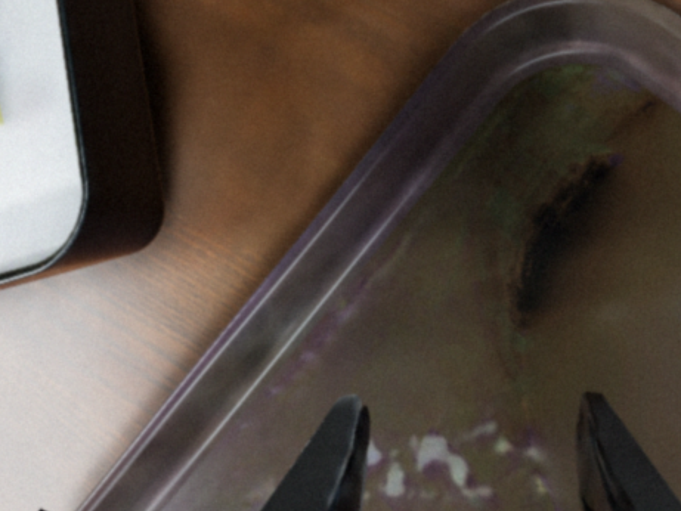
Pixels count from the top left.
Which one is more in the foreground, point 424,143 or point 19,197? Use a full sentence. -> In this photo, of point 424,143 and point 19,197, the one closer to the camera is point 424,143.
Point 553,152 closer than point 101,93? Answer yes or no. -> Yes.
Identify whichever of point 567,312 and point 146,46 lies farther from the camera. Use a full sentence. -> Between point 567,312 and point 146,46, the object deeper in the scene is point 146,46.
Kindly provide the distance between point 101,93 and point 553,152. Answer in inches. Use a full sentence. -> distance from point 101,93 to point 553,152 is roughly 5.7 inches
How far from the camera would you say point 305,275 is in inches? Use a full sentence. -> Point 305,275 is at a depth of 8.1 inches.
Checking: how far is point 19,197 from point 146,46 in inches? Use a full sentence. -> Measured in 3D, the distance from point 19,197 to point 146,46 is 2.8 inches.
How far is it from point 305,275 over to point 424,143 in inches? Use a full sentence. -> The segment joining point 305,275 and point 424,143 has a length of 2.2 inches.
